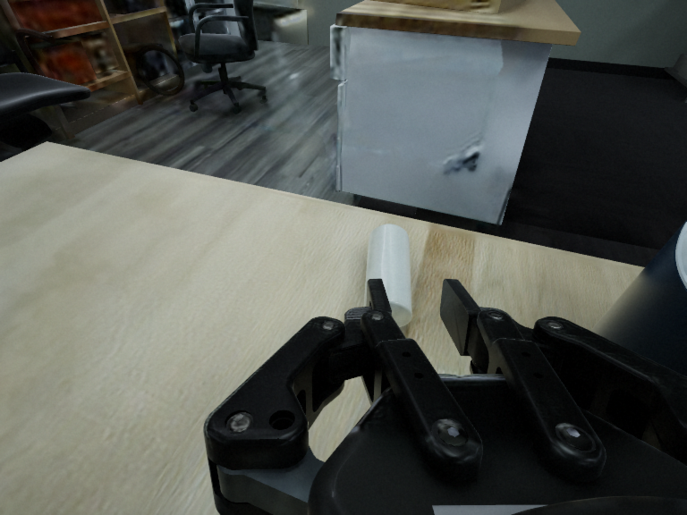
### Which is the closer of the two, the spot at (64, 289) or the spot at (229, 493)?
spot at (229, 493)

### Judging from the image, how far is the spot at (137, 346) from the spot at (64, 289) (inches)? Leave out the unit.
3.6

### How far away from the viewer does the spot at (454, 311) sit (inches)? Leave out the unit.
6.0

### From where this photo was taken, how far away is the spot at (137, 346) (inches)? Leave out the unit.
8.7

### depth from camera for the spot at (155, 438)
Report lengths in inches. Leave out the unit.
7.2

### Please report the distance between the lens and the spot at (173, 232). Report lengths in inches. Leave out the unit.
12.0

